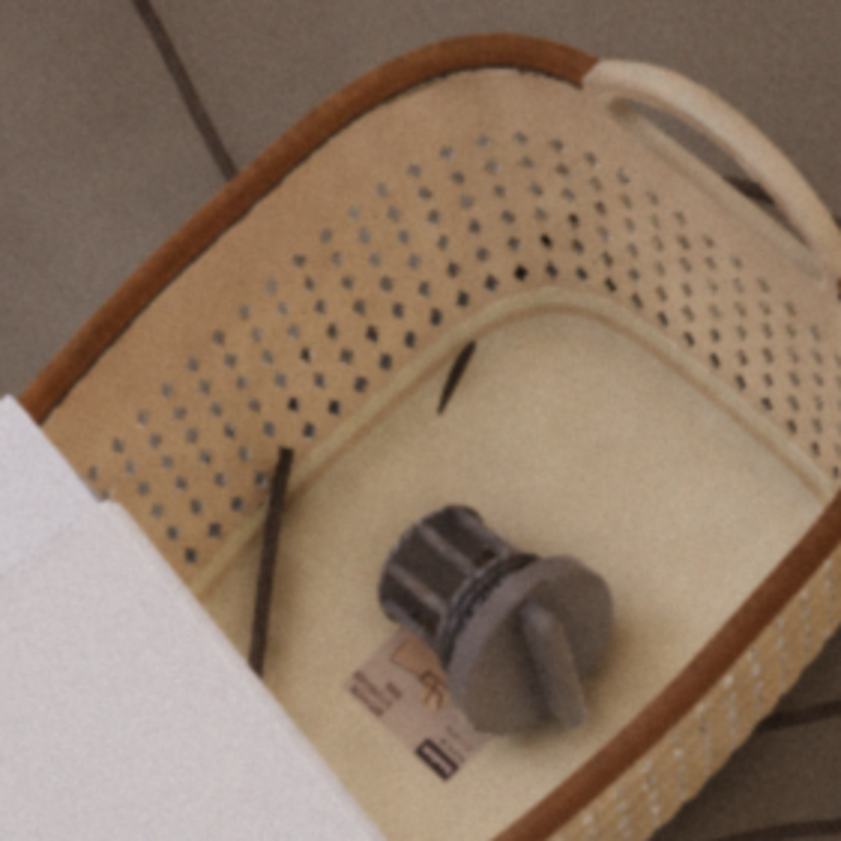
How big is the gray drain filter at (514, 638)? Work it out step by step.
Physical span ≈ 7.8 cm
Endpoints: (380, 575), (588, 673)
Apparent span = √((588 − 380)² + (673 − 575)²) = 230 px
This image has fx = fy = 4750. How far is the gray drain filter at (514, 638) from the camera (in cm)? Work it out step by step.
Depth = focal length × physical span ÷ apparent span = 4750 × 7.8 ÷ 230 = 161.1 cm
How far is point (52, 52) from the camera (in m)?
1.762
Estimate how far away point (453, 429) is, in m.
1.663
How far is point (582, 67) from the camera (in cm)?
153.7
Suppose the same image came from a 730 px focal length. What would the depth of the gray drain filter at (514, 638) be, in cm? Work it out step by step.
Depth = focal length × physical span ÷ apparent span = 730 × 7.8 ÷ 230 = 24.8 cm
